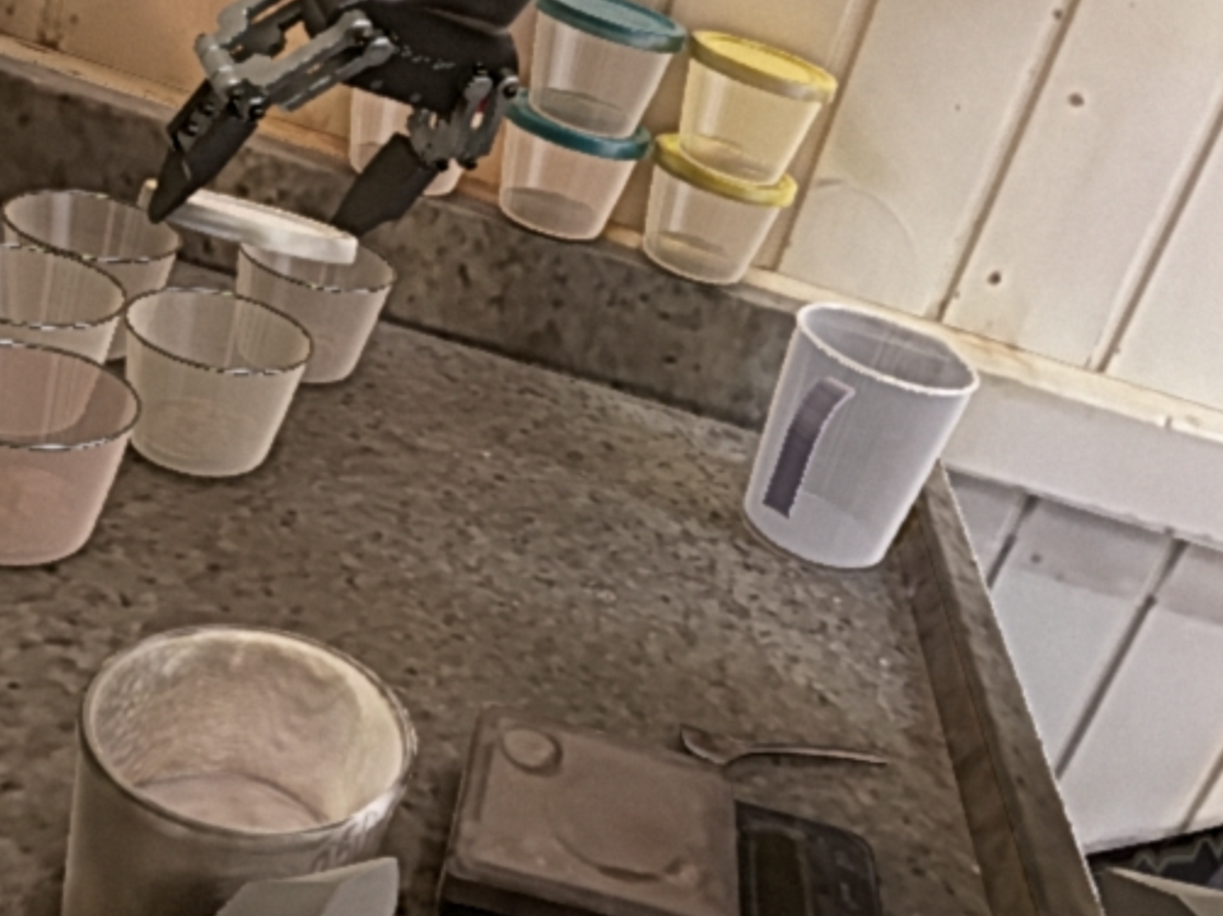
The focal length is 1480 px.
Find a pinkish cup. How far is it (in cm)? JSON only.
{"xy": [52, 437], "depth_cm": 56.0}
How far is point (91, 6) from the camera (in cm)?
80.1
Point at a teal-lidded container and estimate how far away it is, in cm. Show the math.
Location: (568, 71)
Endpoints: (534, 62), (647, 100)
Apparent size = sqrt((647 - 534)^2 + (100 - 62)^2) = 119 px
Real size: about 6.1 cm
Distance from the camera = focal length * real size / apparent size = 1480 * 6.1 / 119 = 75.9 cm
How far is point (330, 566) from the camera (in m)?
0.581
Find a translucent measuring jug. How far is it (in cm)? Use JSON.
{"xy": [863, 466], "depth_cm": 67.8}
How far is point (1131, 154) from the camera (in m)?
0.826
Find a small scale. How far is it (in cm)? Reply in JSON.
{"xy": [715, 897], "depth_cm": 43.8}
